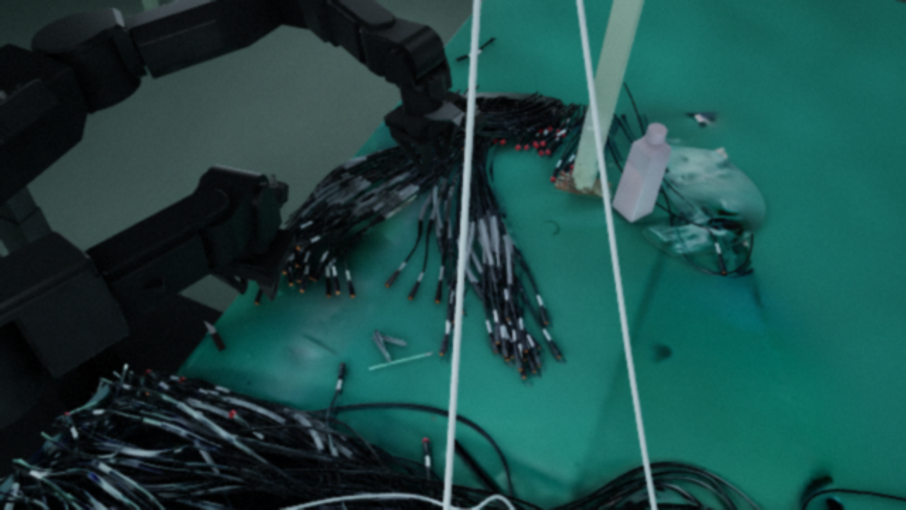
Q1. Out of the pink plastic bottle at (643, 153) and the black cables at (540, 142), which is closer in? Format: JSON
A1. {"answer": "pink plastic bottle"}

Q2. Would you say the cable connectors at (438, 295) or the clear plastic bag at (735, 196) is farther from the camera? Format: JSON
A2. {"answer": "clear plastic bag"}

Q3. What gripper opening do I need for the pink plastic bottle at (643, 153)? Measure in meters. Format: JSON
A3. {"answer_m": 0.07}

